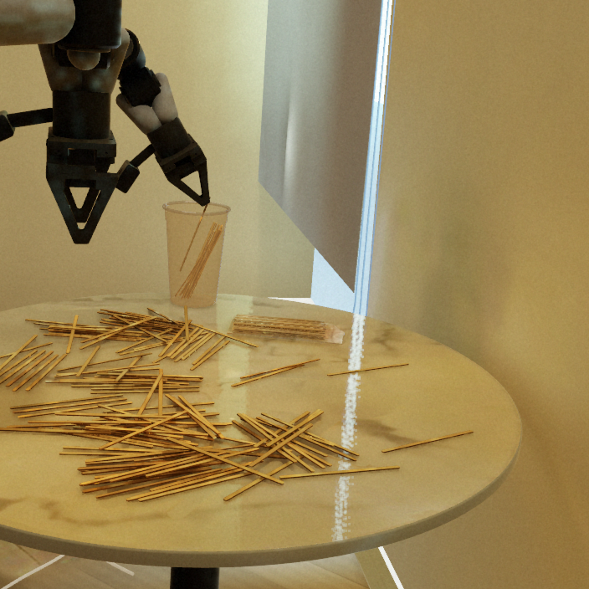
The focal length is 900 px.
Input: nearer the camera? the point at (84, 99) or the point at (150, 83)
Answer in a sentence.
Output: Comparing the point at (84, 99) and the point at (150, 83), the smaller distance from the camera belongs to the point at (84, 99).
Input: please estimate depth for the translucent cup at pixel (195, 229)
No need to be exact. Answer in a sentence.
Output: The depth of the translucent cup at pixel (195, 229) is 55 in.
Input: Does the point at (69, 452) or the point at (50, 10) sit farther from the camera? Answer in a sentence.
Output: For the point at (69, 452) versus the point at (50, 10), the deeper object is the point at (69, 452).
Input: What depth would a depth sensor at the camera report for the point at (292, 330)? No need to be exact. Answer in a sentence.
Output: Along the camera's viewing axis, the point at (292, 330) is 53 in out.
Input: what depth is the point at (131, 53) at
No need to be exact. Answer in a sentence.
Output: The point at (131, 53) lies at roughly 53 in from the camera.
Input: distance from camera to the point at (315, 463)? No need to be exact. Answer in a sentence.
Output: The camera is separated from the point at (315, 463) by 37 in.
